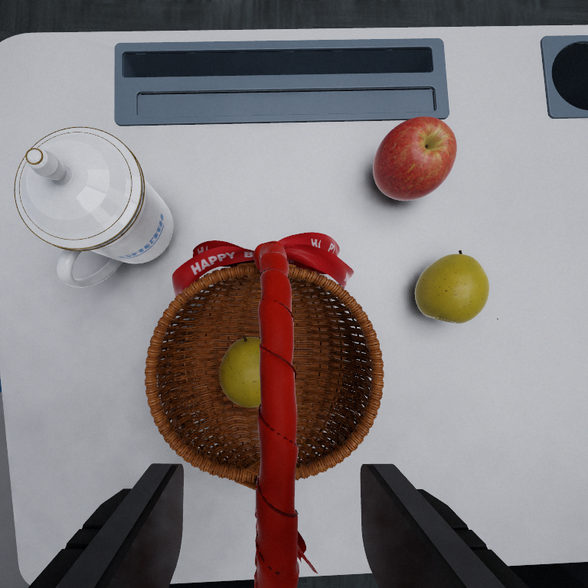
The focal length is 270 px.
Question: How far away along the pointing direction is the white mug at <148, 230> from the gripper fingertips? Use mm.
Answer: 161 millimetres

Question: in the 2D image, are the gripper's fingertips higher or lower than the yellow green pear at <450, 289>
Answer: Lower

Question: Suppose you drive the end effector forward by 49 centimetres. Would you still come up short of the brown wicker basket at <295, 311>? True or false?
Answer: False

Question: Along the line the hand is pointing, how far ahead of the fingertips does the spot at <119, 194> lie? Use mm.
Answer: 115 millimetres

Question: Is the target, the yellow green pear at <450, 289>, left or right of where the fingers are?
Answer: Right

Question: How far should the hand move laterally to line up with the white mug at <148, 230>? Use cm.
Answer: Left 10.0 centimetres

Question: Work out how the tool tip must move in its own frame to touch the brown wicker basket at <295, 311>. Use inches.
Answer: Right 1.2 inches, up 1.9 inches, forward 8.2 inches

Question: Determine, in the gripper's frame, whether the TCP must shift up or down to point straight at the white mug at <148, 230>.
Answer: Up

